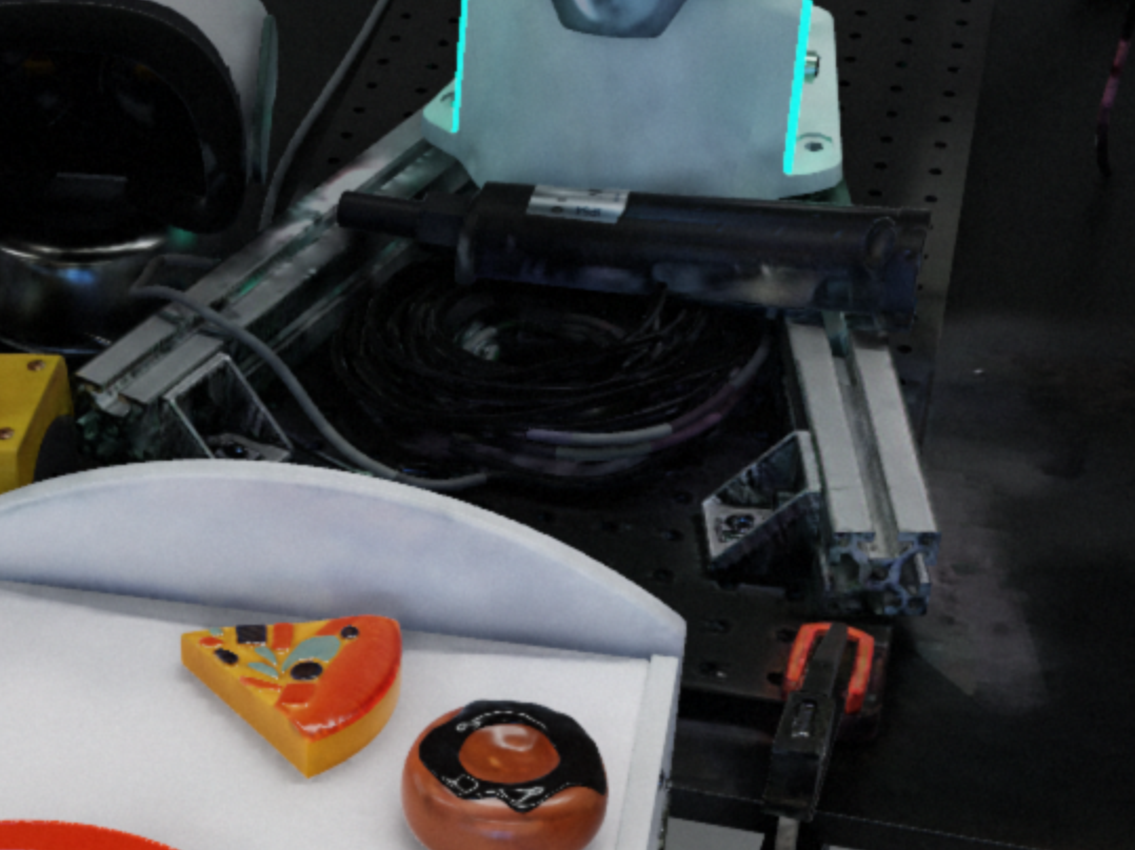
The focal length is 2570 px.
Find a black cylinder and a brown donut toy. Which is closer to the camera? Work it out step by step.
Black cylinder: at (702, 268), depth ≈ 104.6 cm
Brown donut toy: at (470, 790), depth ≈ 73.4 cm
Compare the depths: 73.4 < 104.6
Closer: brown donut toy
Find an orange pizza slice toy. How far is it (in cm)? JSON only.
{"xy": [308, 710], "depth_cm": 77.5}
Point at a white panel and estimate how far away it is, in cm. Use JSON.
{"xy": [97, 527], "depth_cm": 83.3}
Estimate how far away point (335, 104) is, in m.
1.302
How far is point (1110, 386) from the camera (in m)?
1.095
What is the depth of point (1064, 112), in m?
1.264
